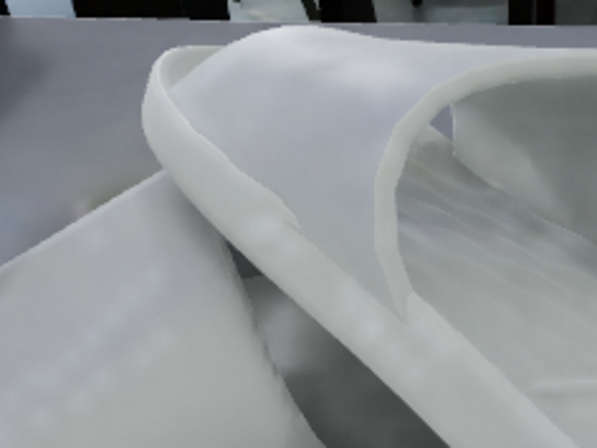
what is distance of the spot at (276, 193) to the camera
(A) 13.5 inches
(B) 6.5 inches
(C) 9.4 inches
(B)
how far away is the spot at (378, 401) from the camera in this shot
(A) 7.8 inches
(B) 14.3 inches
(A)
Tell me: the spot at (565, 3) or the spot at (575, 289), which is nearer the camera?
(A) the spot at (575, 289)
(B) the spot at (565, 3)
(A)
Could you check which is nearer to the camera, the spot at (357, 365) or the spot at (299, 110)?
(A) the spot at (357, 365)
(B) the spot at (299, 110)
(B)
